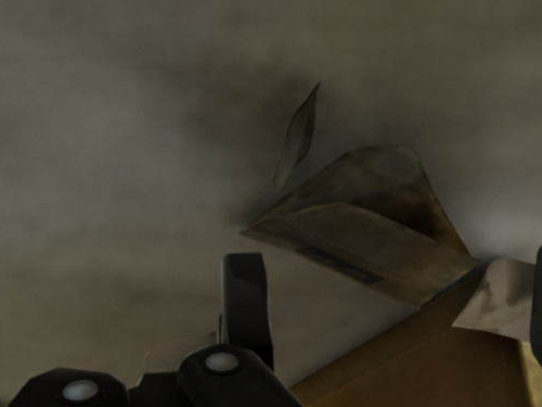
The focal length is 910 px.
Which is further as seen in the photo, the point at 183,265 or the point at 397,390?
the point at 397,390

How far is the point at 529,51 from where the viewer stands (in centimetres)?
18.2

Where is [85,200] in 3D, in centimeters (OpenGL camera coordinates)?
(-4.5, 0.1, -22.0)

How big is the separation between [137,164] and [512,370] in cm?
11.0

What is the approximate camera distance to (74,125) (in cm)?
19.5

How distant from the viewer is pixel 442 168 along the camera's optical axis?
215 millimetres

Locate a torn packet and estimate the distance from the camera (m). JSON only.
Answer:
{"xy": [353, 228], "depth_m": 0.194}

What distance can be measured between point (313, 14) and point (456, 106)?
43 mm

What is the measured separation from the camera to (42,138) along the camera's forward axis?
0.199m

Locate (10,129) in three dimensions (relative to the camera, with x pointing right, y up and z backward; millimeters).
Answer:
(-56, 16, -196)

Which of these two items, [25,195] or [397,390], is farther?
[397,390]

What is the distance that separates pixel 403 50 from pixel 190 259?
0.305ft

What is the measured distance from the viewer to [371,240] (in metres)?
0.196

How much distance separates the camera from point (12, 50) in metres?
0.175

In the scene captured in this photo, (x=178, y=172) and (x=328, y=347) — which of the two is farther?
(x=328, y=347)

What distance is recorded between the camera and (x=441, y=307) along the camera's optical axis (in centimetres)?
26.6

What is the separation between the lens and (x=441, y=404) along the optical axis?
0.254 meters

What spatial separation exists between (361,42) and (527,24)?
32 millimetres
